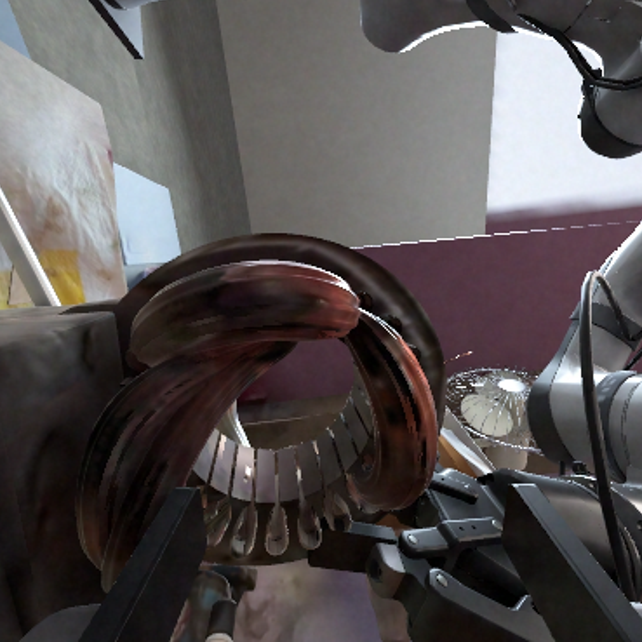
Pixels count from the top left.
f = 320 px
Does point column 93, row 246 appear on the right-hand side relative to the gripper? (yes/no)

no

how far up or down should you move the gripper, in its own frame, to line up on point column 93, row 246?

up 69 mm

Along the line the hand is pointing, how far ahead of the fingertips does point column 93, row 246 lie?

~245 mm

